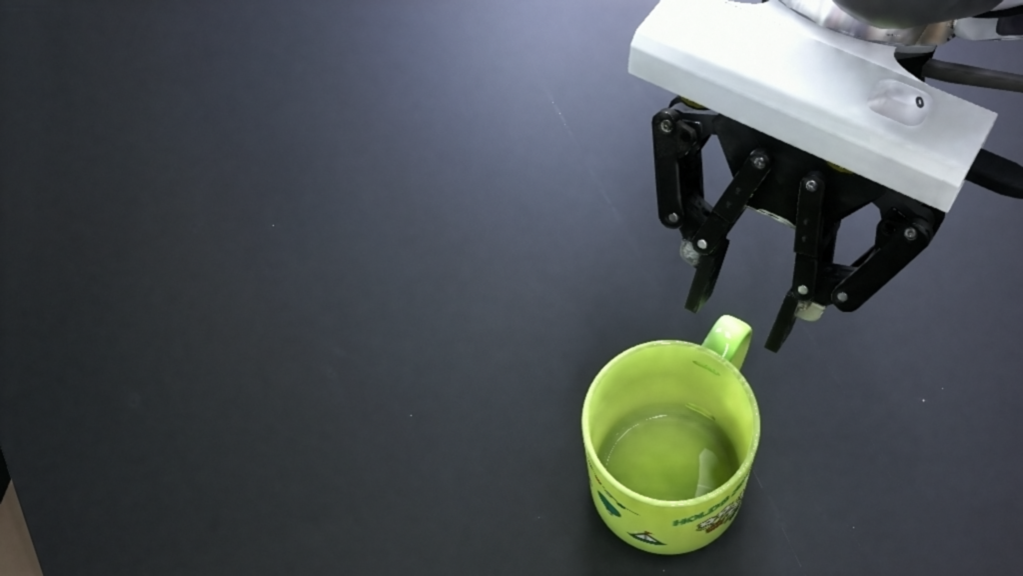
how wide the yellow green mug is (inches)? A rough figure will do.
around 3 inches
